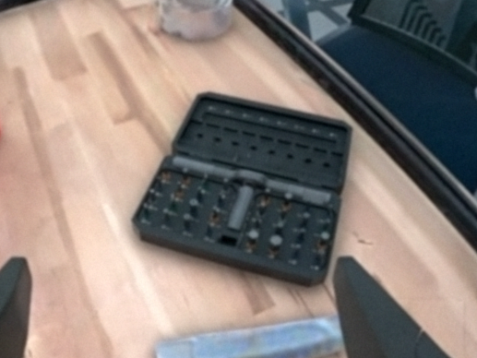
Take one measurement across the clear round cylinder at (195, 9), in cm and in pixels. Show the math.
Physical size ≈ 9.2 cm
Edges: (159, 9), (231, 9)
Size in the image = 231 − 159 = 72 px
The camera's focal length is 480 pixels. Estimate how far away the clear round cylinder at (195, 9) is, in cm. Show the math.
Depth = focal length × physical size ÷ size in the image = 480 × 9.2 ÷ 72 = 61.3 cm
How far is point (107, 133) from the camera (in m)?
0.489
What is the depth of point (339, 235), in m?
0.386
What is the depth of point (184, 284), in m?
0.363
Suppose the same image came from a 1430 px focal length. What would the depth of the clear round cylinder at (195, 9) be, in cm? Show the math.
Depth = focal length × physical size ÷ size in the image = 1430 × 9.2 ÷ 72 = 182.7 cm
